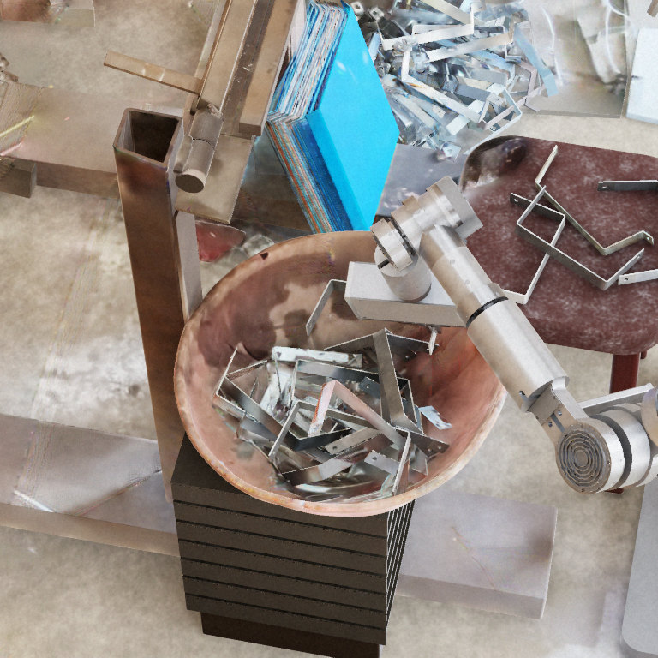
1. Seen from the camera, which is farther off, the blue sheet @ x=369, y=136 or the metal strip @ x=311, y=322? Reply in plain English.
That's the blue sheet.
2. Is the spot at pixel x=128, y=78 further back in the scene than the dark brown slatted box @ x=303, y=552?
Yes
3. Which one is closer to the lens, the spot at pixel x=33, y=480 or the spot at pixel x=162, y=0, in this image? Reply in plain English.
The spot at pixel x=33, y=480 is the nearer one.
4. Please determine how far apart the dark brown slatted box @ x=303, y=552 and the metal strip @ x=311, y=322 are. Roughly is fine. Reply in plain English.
roughly 0.3 m
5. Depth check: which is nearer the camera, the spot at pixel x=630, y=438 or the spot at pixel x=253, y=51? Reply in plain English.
The closer one is the spot at pixel x=630, y=438.
